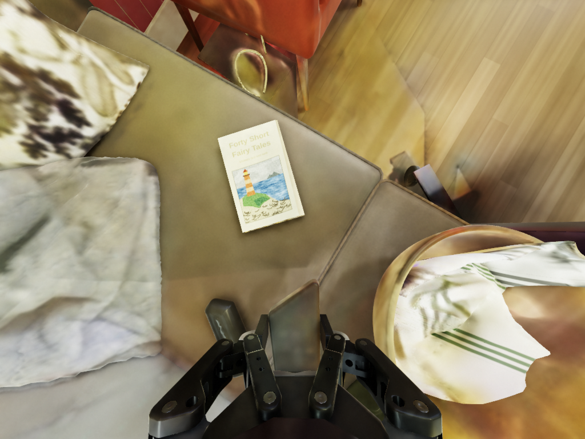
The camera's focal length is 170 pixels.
How far back from the lens is the point at 562,401?
(A) 31 cm
(B) 22 cm
(B) 22 cm
Check whether the distance from the camera to the point at 241,76 is below 100 cm.
(A) No
(B) Yes
(B) Yes
Of the two, the point at 372,410 and the dark tapered block at 293,343, which one is farther back?
(A) the point at 372,410
(B) the dark tapered block at 293,343
(A) the point at 372,410
Can you tell how far the point at 396,424 is from the camera?
(A) 14 cm
(B) 8 cm
(B) 8 cm
What's the distance between the dark tapered block at 293,343 and the point at 372,410?
(A) 60 cm
(B) 28 cm
(C) 129 cm
(D) 277 cm
(B) 28 cm
How far off is the point at 360,314 from whoever took this picture?
(A) 34 cm
(B) 21 cm
(C) 13 cm
(A) 34 cm
